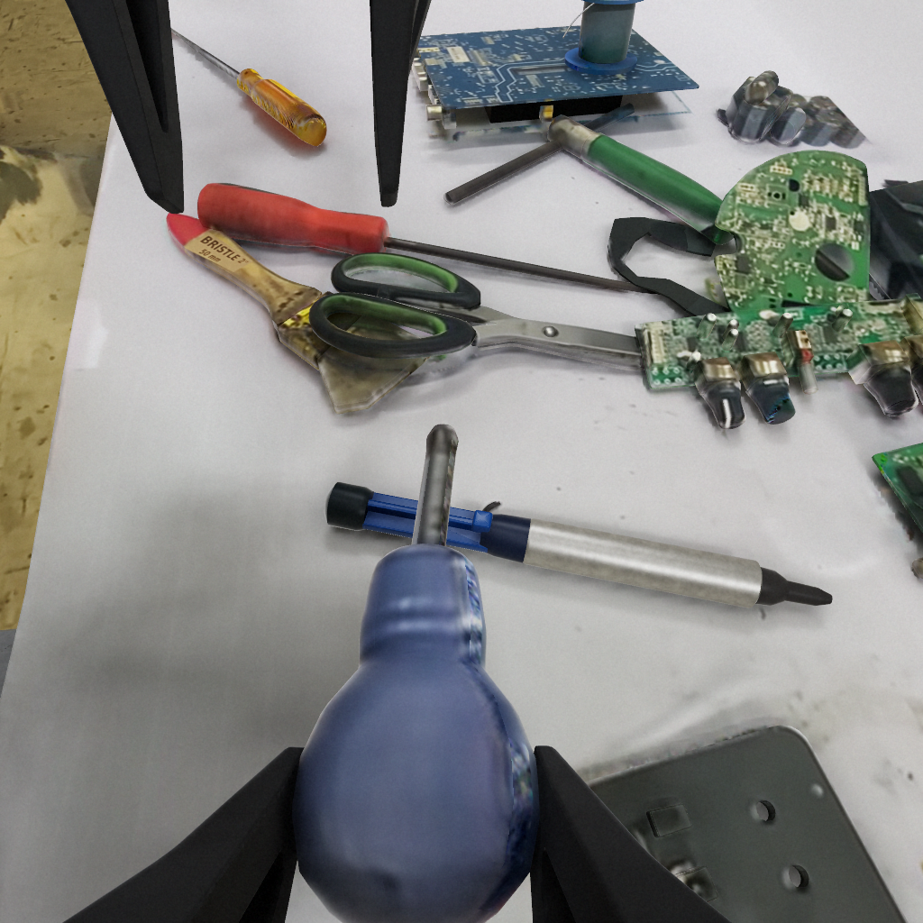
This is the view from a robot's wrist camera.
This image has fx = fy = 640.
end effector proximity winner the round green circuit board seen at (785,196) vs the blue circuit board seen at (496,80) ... The round green circuit board
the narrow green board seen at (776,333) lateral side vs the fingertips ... Right
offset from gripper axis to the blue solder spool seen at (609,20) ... Right 99 millimetres, up 222 millimetres
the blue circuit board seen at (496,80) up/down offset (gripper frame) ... Up 190 millimetres
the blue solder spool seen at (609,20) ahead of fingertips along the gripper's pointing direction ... 361 millimetres
